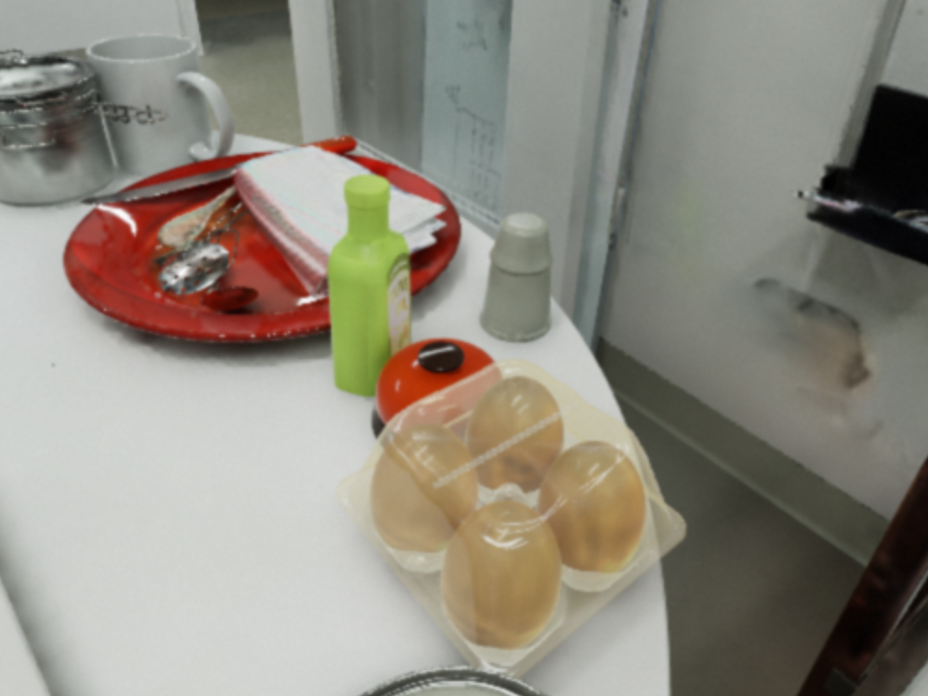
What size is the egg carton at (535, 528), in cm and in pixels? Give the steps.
Physical size: about 10.1 cm
Endpoints: (426, 396), (600, 608)
Size in the image = sqrt((600 - 426)^2 + (608 - 396)^2) = 274 px
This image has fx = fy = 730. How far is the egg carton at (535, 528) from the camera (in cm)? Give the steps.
Depth = focal length * physical size / size in the image = 730 * 10.1 / 274 = 26.9 cm
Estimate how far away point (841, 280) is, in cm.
107.5
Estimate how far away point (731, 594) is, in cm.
114.0
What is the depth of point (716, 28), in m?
1.09
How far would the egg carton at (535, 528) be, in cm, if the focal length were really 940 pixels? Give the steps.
Depth = focal length * physical size / size in the image = 940 * 10.1 / 274 = 34.6 cm
